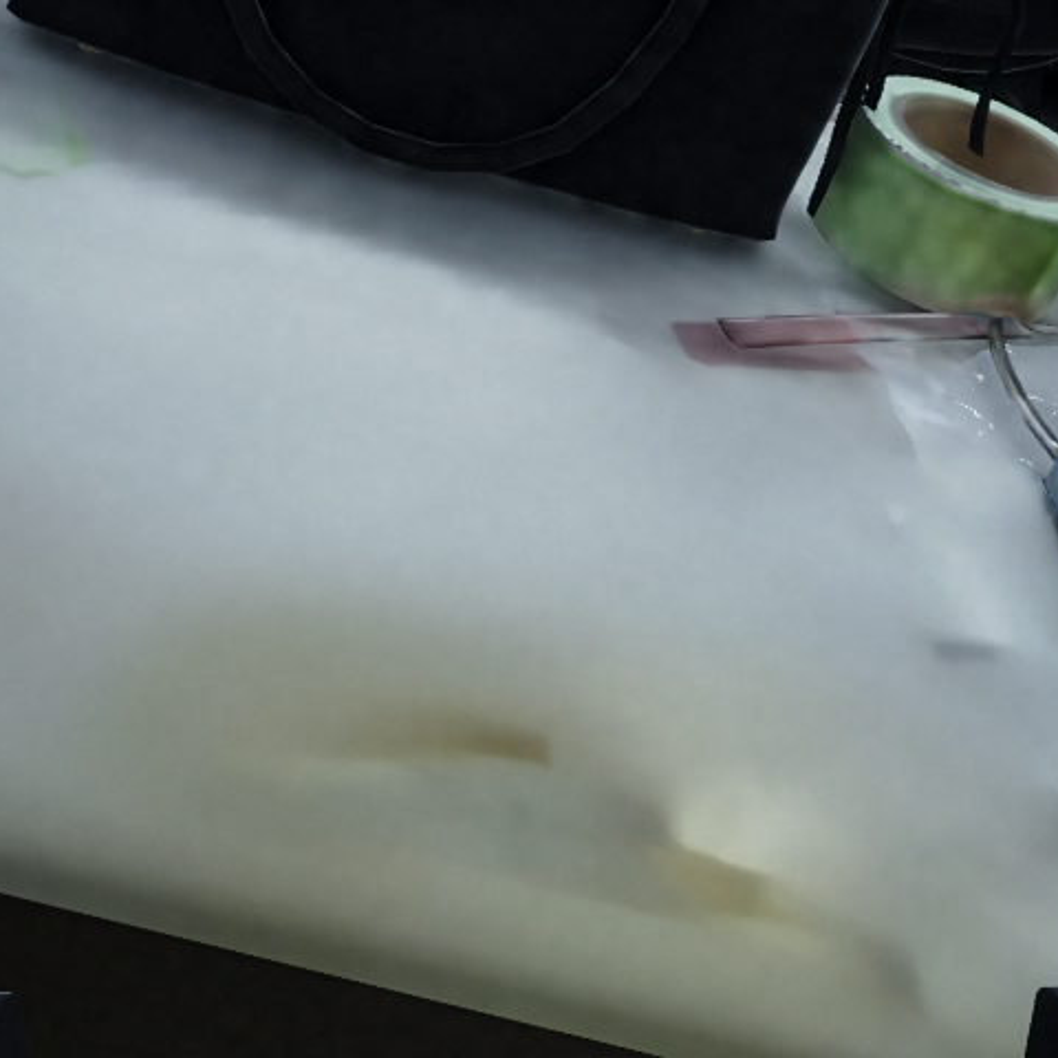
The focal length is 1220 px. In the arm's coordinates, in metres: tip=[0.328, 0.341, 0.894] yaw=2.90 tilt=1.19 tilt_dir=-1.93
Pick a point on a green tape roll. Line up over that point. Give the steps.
Green tape roll: at (878, 197)
Spot straight below the gripper: below the image
Gap right in the image ≈ 0.167 m
Gap up in the image ≈ 0.395 m
Image right, in the arm's axes = (cos(yaw), sin(yaw)) = (cos(2.90), sin(2.90)) = (-0.971, 0.239)
Image up, in the arm's axes = (-sin(yaw), cos(yaw)) = (-0.239, -0.971)
Move = gap right * image right + gap up * image up = 0.167 * (-0.971, 0.239) + 0.395 * (-0.239, -0.971) = (-0.257, -0.344) m
Goal = tip + move = (0.328, 0.341) + (-0.257, -0.344) = (0.071, -0.003) m
Distance to move = sqrt((-0.257)^2 + (-0.344)^2) = 0.429 m
Lined up already (within 0.02 m)? 0.429 >= 0.02, so no
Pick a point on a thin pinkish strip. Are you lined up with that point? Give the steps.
Thin pinkish strip: at (856, 329)
Spot straight below the gripper: below the image
Gap right in the image ≈ 0.156 m
Gap up in the image ≈ 0.331 m
Image right, in the arm's axes = (cos(yaw), sin(yaw)) = (cos(2.90), sin(2.90)) = (-0.971, 0.239)
Image up, in the arm's axes = (-sin(yaw), cos(yaw)) = (-0.239, -0.971)
Move = gap right * image right + gap up * image up = 0.156 * (-0.971, 0.239) + 0.331 * (-0.239, -0.971) = (-0.231, -0.284) m
Goal = tip + move = (0.328, 0.341) + (-0.231, -0.284) = (0.097, 0.057) m
Distance to move = sqrt((-0.231)^2 + (-0.284)^2) = 0.366 m
Lined up (within 0.02 m)? 0.366 >= 0.02, so no
